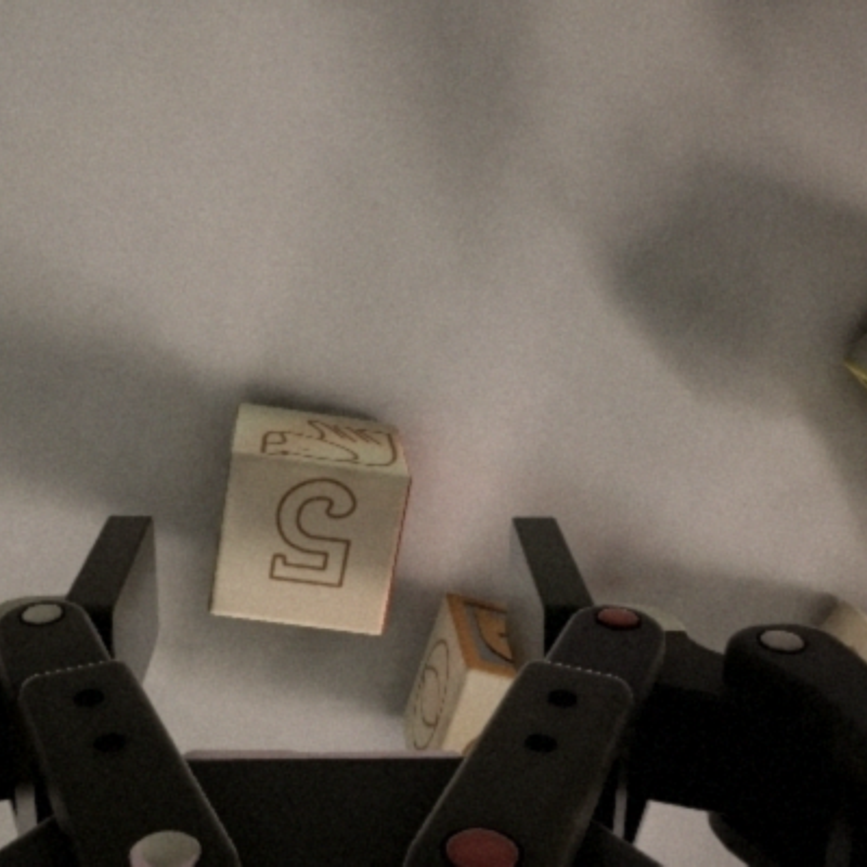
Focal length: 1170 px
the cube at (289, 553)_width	1.2 inches.
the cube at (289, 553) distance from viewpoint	7.8 inches.
